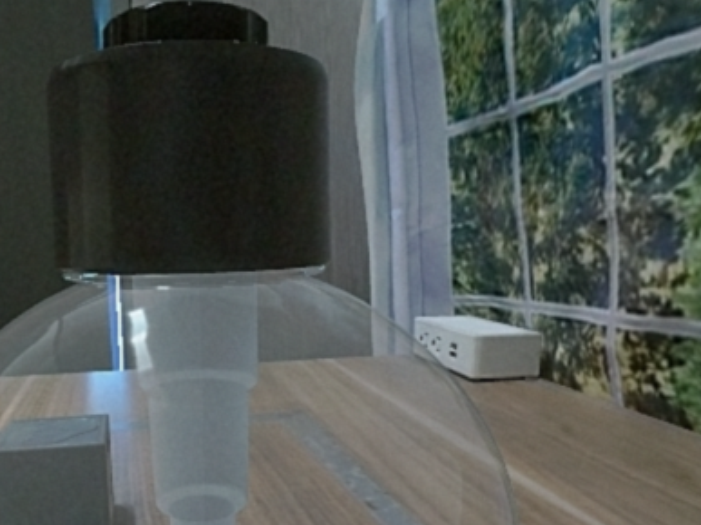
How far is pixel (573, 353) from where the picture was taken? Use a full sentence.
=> Along the camera's viewing axis, pixel (573, 353) is 651 mm out.
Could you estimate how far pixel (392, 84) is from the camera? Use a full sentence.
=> Pixel (392, 84) appears at a camera distance of 921 mm.
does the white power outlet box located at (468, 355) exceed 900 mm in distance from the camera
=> no
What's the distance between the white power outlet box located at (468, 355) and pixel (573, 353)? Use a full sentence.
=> A string stretched from the white power outlet box located at (468, 355) to pixel (573, 353) would measure 90 mm.
